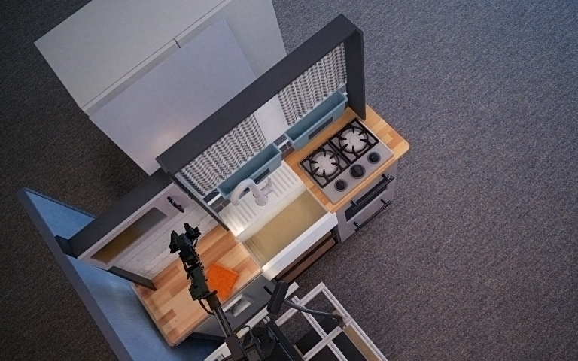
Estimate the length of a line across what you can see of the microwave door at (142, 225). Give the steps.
Actual size ~ 32.4 cm
Opposite edges: (92, 265), (184, 192)
Size in the image = sqrt((184 - 92)**2 + (265 - 192)**2) = 117 px
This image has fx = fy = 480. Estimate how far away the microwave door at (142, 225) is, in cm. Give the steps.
Distance from the camera = focal length * actual size / size in the image = 480 * 32.4 / 117 = 132.9 cm
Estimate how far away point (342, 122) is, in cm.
184.0
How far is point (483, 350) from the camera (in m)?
1.962
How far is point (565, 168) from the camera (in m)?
2.169
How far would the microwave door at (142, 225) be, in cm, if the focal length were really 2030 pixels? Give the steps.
Distance from the camera = focal length * actual size / size in the image = 2030 * 32.4 / 117 = 562.2 cm
